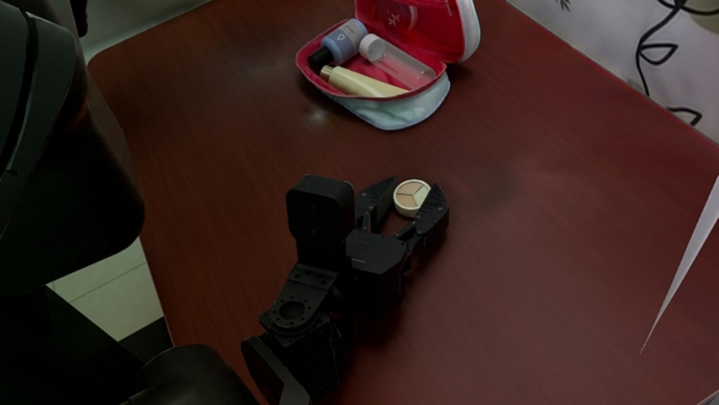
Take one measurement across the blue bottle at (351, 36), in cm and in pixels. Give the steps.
Physical size ~ 6.4 cm
Edge pixels: (330, 51), (365, 28)
Size in the image = sqrt((365 - 330)**2 + (51 - 28)**2) = 42 px
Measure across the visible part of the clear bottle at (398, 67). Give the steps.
Physical size ~ 3.6 cm
Edge pixels: (393, 76), (407, 53)
Size in the image = sqrt((407 - 393)**2 + (76 - 53)**2) = 27 px
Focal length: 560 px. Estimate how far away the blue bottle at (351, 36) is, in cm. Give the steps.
Distance from the camera = focal length * physical size / size in the image = 560 * 6.4 / 42 = 85.3 cm
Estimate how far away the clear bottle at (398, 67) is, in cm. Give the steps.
Distance from the camera = focal length * physical size / size in the image = 560 * 3.6 / 27 = 74.7 cm
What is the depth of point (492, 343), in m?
0.536
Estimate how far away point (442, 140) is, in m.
0.709
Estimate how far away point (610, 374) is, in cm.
49.9
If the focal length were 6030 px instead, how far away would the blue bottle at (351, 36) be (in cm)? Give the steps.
Distance from the camera = focal length * physical size / size in the image = 6030 * 6.4 / 42 = 918.9 cm
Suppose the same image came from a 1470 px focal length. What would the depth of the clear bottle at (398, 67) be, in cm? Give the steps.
Distance from the camera = focal length * physical size / size in the image = 1470 * 3.6 / 27 = 196.0 cm
